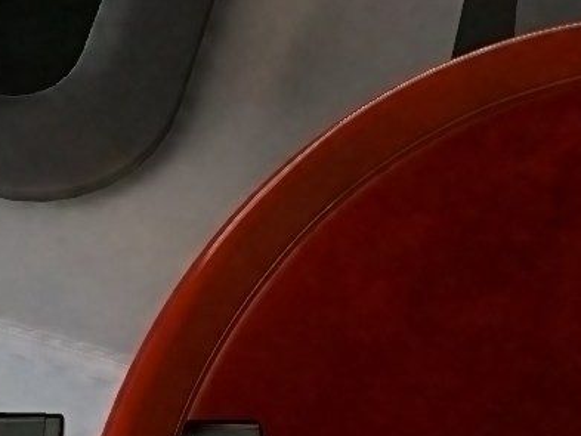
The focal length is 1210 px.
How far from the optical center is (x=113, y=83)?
0.580 ft

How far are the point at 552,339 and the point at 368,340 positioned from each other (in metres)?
0.023

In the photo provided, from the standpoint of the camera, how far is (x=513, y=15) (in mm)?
196

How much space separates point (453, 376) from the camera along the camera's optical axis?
5.23 inches

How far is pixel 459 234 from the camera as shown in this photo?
0.121 metres

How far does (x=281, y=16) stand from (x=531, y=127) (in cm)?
8.5

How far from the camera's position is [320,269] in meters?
0.109

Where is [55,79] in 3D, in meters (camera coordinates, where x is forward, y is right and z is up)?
(0.261, -0.051, 0.030)

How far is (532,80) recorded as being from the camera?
0.104 m

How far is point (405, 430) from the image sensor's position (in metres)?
0.132

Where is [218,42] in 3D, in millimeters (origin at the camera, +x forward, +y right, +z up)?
(185, -11, 26)

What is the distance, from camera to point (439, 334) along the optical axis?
0.129 meters

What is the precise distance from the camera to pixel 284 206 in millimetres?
96

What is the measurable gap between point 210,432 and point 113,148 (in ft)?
0.290

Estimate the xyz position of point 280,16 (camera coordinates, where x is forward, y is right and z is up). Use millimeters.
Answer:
(189, -2, 31)
